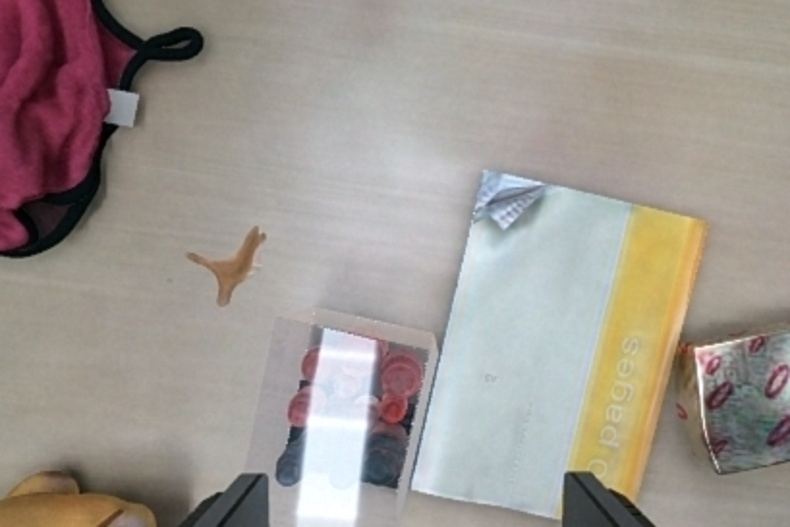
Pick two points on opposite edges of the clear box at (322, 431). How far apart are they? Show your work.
Real span ≈ 7.9 cm
Opposite edges: (255, 417), (415, 452)
Apparent span = √((415 - 255)² + (452 - 417)²) = 164 px
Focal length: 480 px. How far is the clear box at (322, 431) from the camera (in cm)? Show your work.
Distance = focal length · real span / apparent span = 480 · 7.9 / 164 = 23.1 cm
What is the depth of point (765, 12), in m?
0.30
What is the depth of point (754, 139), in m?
0.31
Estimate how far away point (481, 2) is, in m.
0.30
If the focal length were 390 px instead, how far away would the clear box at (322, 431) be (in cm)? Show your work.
Distance = focal length · real span / apparent span = 390 · 7.9 / 164 = 18.8 cm
